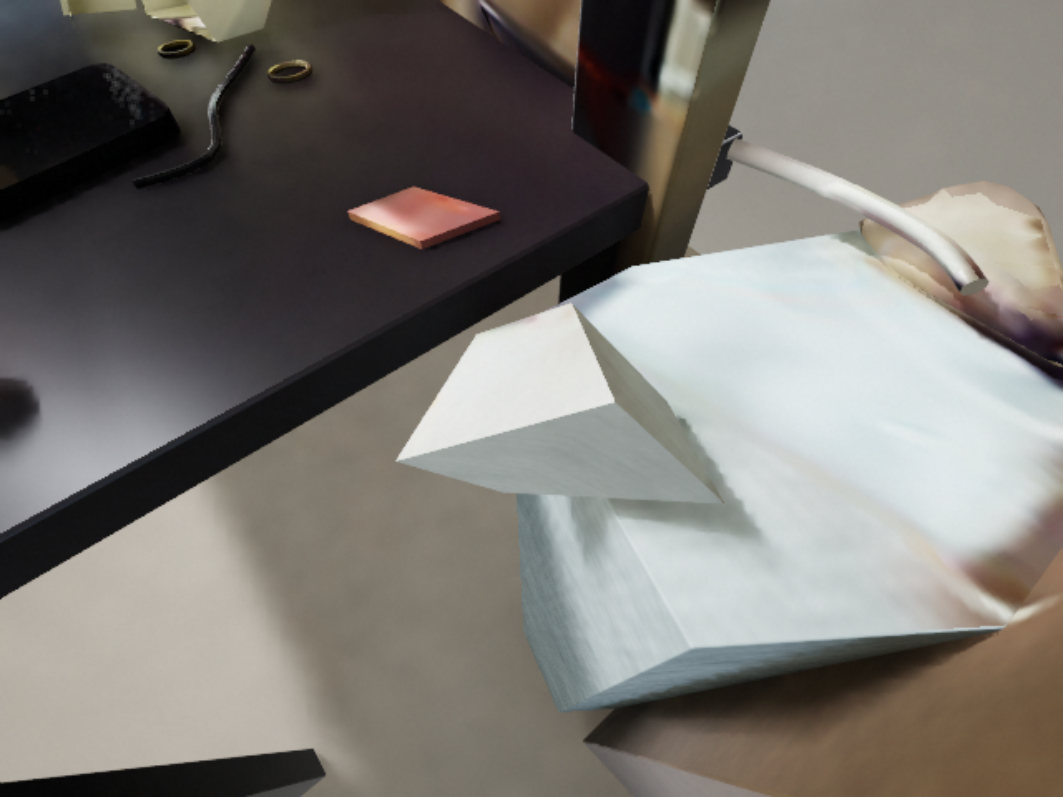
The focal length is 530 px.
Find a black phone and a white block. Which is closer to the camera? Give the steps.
Black phone: at (39, 120), depth ≈ 22.5 cm
White block: at (560, 427), depth ≈ 12.2 cm
Depths: 12.2 < 22.5
Answer: white block
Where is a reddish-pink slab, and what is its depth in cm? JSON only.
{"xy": [396, 216], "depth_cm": 20.5}
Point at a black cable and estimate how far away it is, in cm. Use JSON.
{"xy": [200, 163], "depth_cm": 22.3}
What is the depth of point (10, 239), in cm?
20.2
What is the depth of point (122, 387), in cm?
16.7
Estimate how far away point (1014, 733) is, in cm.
10.7
